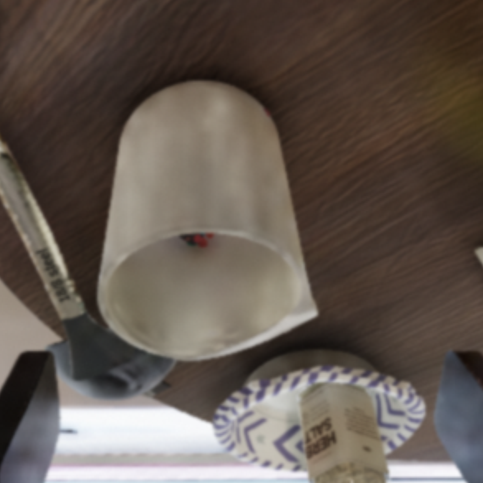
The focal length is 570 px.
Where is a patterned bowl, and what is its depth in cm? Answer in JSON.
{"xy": [269, 437], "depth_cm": 46.0}
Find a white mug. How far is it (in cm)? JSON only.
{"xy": [167, 182], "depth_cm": 20.5}
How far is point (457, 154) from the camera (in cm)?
29.0
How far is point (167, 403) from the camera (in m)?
0.465
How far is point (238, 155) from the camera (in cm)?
21.6
